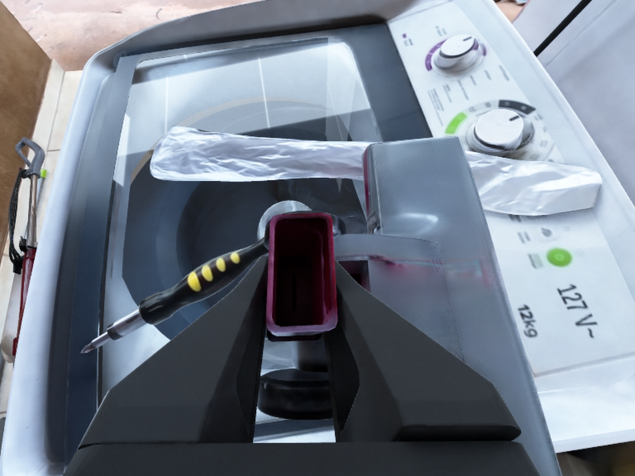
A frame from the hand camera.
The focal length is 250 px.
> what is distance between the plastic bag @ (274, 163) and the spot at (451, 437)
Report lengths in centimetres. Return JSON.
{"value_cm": 30}
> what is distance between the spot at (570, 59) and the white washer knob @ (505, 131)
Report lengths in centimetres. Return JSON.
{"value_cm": 19}
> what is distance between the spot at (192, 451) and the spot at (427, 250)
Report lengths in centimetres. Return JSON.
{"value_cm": 15}
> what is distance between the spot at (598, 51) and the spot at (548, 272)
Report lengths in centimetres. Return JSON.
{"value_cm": 30}
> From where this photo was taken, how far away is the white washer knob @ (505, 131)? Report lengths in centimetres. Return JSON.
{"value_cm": 31}
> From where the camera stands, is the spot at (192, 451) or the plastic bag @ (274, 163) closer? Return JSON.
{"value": "spot at (192, 451)"}
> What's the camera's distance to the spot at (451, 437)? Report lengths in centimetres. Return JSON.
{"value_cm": 4}
